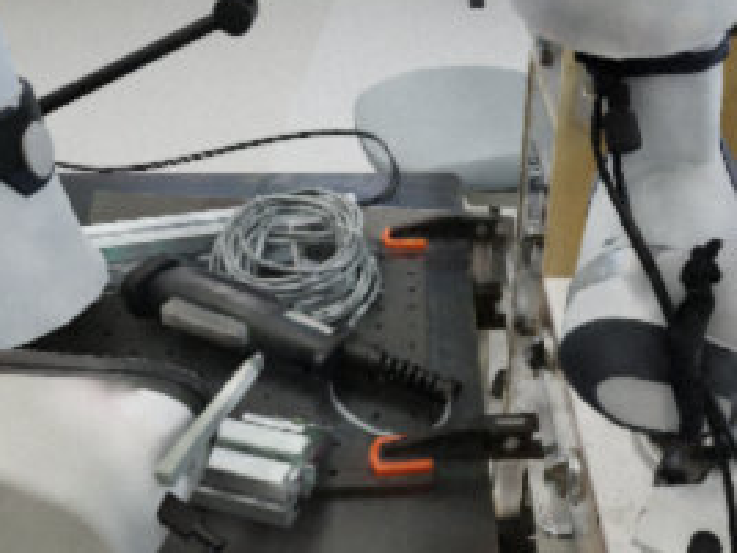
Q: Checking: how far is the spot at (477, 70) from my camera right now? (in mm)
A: Approx. 1746 mm
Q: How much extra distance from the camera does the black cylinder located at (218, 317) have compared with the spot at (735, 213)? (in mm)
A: Approx. 143 mm
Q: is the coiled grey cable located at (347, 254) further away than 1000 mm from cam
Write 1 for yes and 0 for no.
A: 0
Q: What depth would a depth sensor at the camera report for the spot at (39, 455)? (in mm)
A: Approx. 323 mm
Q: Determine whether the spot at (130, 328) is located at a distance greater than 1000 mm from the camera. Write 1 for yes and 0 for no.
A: 0
